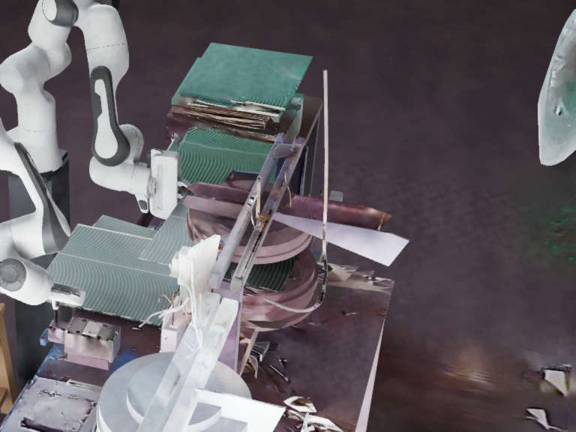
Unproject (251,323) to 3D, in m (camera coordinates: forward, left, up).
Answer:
(2.983, 0.090, -0.266)

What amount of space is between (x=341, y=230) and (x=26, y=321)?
1.475 m

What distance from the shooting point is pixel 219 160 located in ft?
11.932

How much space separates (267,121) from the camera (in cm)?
382.0

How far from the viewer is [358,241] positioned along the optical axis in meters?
2.924

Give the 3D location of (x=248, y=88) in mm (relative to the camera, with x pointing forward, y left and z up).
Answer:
(3865, 126, 407)

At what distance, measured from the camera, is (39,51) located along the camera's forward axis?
136.73 inches

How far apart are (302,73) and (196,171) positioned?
0.621 metres

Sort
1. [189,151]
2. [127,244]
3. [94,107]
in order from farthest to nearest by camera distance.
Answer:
[189,151]
[127,244]
[94,107]

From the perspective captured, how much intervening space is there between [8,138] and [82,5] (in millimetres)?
664

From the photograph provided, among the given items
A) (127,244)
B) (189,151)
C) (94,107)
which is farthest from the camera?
(189,151)

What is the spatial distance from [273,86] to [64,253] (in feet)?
3.063

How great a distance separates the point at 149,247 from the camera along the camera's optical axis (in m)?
3.001

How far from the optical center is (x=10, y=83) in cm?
341.3

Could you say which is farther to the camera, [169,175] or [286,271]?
[169,175]

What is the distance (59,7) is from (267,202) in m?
0.783

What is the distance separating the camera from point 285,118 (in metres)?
3.857

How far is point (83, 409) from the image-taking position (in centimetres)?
288.3

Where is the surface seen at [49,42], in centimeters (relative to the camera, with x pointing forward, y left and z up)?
(338.2, 66.6, 48.6)

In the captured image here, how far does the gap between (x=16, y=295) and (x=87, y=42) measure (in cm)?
86.0

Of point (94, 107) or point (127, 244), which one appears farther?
point (127, 244)

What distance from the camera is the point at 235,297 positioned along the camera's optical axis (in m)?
2.721

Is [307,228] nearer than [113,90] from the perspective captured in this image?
Yes
